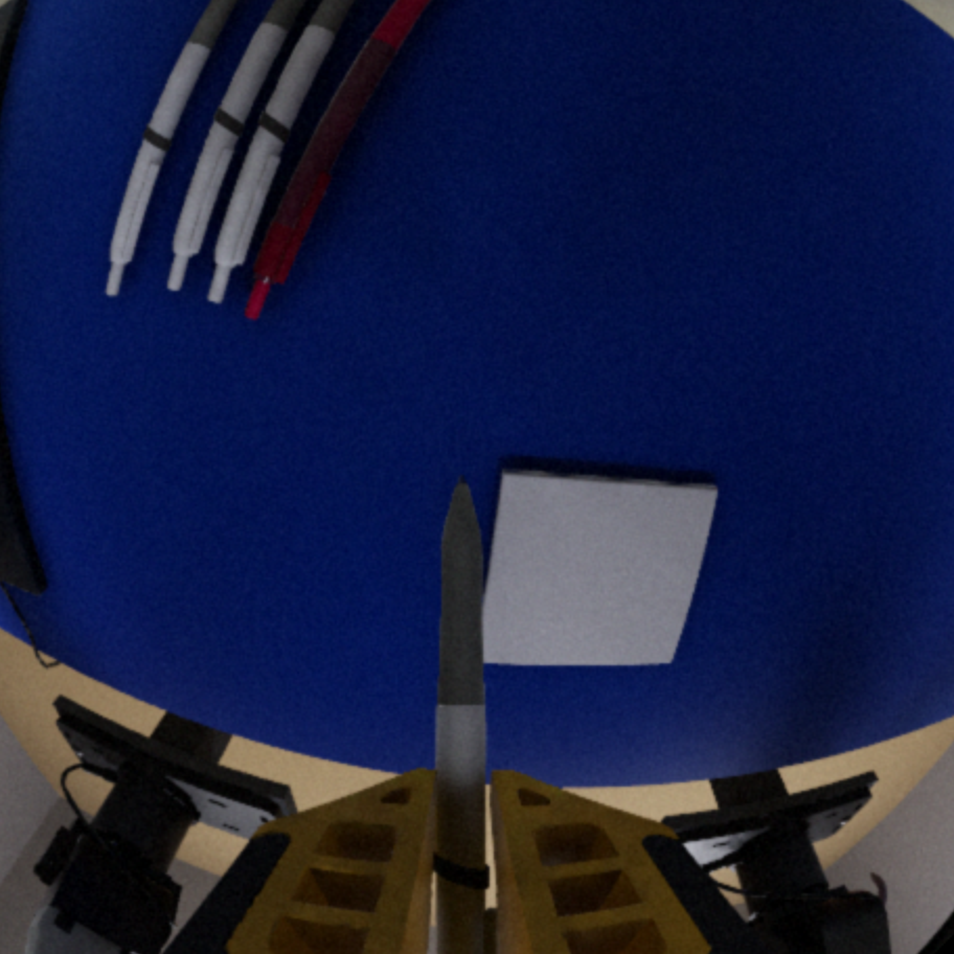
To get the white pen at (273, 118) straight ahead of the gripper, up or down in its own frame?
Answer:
up
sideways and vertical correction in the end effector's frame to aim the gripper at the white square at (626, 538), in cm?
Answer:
5.6 cm to the right; 1.8 cm up
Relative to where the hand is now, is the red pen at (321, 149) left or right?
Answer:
left
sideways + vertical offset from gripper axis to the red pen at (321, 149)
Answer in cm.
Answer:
4.0 cm to the left; 14.0 cm up
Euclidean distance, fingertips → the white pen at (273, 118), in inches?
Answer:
7.0 in
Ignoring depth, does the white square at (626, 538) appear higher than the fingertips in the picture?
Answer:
yes
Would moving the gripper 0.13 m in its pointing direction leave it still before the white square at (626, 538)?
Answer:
no
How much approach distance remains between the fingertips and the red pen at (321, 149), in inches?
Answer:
2.8 in
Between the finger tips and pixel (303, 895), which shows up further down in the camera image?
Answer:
pixel (303, 895)
